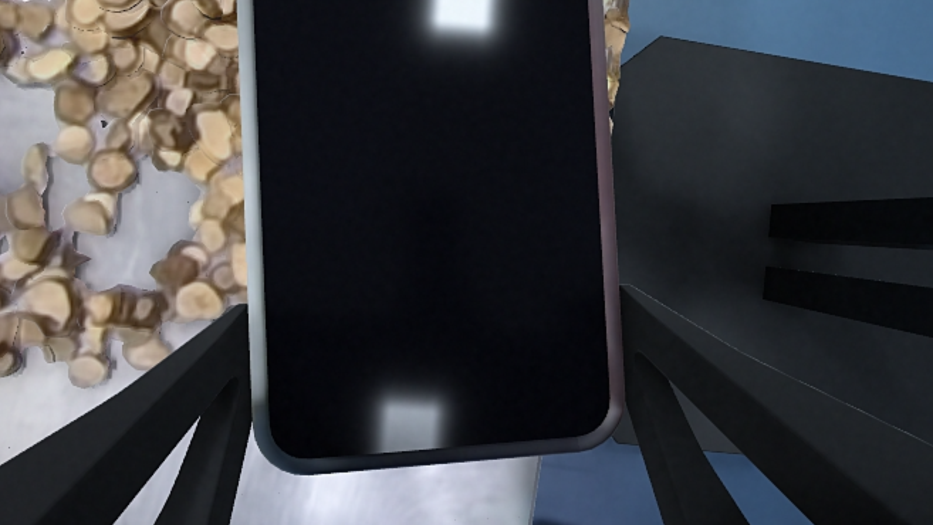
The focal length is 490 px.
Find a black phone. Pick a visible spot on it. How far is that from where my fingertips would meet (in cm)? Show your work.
Where the fingertips would meet: pixel (439, 314), depth ≈ 11.0 cm
Black phone: pixel (438, 317), depth ≈ 10.3 cm
Ahead = object depth − fingertip depth = 10.3 − 11.0 = -0.7 cm
Right of the fingertips ≈ 0.0 cm
Down from the fingertips ≈ -0.1 cm
Total distance = √(ahead² + right² + down²) = √((-0.7)² + 0.0² + (-0.1)²) = 0.7 cm
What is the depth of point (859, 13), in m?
1.05
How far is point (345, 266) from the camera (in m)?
0.10
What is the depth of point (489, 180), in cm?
10.5
